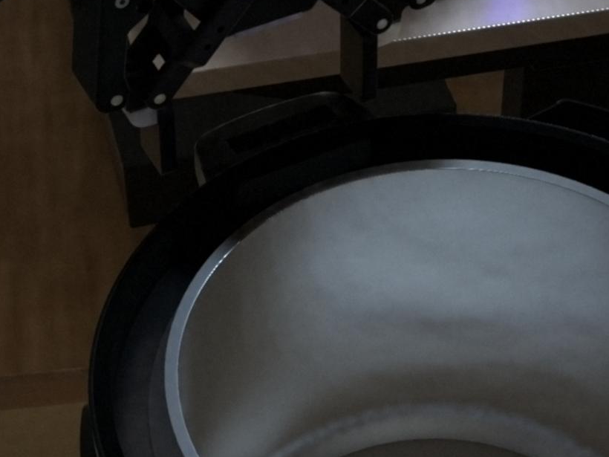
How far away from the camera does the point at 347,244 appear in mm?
831

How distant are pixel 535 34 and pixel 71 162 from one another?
1120 millimetres

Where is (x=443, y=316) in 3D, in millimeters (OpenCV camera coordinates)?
(60, 38, 872)

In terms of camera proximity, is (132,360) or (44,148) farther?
(44,148)

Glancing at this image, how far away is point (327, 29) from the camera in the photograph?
45.50 inches

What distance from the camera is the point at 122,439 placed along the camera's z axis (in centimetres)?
73.7

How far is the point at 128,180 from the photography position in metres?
2.016

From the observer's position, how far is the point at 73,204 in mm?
2171

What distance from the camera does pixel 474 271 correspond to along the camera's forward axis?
0.851 metres

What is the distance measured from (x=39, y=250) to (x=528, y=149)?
1347mm

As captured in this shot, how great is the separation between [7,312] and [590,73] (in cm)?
93.0

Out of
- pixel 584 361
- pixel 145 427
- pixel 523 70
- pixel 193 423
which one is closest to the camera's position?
pixel 145 427

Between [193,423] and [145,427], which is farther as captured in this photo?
[193,423]

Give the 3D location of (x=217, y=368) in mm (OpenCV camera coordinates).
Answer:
(-35, 56, 810)

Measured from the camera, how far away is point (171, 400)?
72.8 centimetres

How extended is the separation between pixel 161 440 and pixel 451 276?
0.153 meters

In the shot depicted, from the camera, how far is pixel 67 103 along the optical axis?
228.6 cm

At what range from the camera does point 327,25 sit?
45.59 inches

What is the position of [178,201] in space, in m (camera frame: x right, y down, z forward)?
(-0.129, -0.027, 2.055)

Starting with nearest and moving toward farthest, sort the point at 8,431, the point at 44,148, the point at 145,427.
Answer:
the point at 145,427
the point at 8,431
the point at 44,148

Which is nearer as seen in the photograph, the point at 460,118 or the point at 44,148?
the point at 460,118

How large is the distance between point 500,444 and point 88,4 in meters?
0.293

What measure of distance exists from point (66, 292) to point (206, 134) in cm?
126.5
